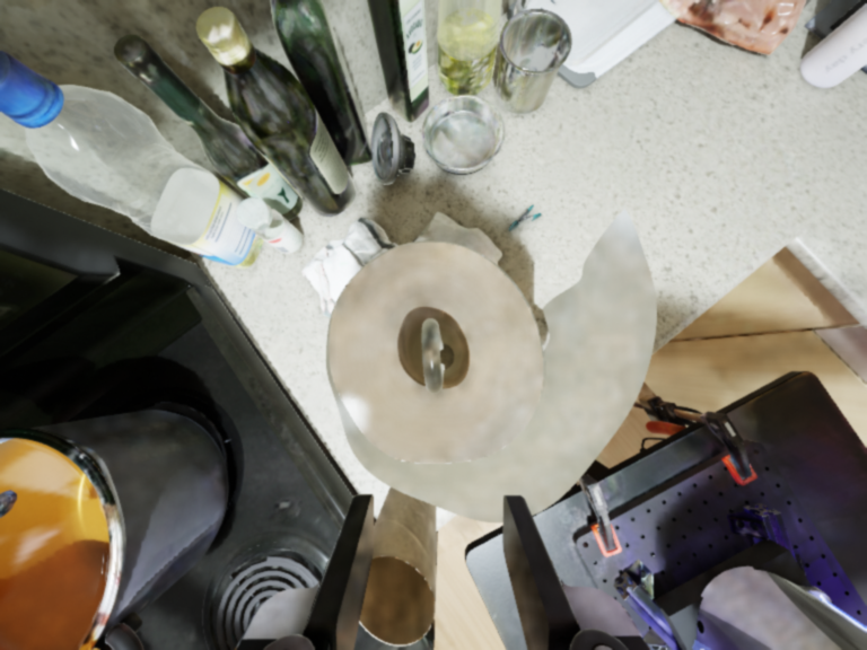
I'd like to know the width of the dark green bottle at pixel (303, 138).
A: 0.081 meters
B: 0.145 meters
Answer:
A
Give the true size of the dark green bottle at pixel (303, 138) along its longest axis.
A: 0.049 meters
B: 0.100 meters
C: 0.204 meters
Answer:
C
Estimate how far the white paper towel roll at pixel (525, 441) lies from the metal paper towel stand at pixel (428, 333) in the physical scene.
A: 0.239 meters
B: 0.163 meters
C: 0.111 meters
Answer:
B
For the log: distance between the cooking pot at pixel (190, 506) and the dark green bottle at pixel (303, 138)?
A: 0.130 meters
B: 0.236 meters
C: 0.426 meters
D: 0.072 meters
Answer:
C
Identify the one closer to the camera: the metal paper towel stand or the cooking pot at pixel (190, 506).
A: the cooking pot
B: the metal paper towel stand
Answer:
B
